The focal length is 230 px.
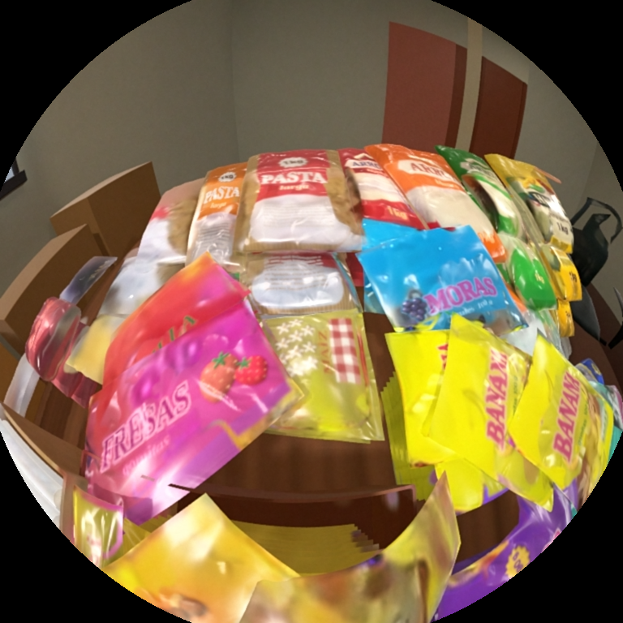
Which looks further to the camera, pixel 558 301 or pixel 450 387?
pixel 558 301

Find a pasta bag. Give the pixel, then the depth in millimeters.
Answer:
(281,194), 271 millimeters

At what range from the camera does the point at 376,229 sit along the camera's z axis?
0.24 metres

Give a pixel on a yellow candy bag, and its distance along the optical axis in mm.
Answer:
(467, 395), 108 mm

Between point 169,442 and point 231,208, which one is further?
point 231,208

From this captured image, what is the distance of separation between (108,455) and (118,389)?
44 mm

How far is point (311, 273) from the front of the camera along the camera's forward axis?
24.6cm

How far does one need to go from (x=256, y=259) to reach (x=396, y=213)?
179mm

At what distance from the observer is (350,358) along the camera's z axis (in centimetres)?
18.0

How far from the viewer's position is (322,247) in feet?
0.78

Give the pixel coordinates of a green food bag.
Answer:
[500, 209]

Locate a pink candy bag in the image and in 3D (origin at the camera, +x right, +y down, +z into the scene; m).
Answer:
(161, 410), at (-0.079, 0.052, 0.096)

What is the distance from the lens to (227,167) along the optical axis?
0.39m

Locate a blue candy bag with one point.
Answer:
(475, 285)

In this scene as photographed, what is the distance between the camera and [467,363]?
0.12 m

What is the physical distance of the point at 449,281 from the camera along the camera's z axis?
18.0cm

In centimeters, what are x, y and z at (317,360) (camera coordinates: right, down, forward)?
(0.4, 3.6, 16.6)

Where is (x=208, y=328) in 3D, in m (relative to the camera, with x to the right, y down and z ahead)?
(-0.069, 0.012, 0.144)

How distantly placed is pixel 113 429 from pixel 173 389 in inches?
1.90

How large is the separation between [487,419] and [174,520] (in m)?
0.15

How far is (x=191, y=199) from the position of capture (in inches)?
13.99

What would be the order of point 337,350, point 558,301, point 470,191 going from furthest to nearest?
point 470,191, point 558,301, point 337,350
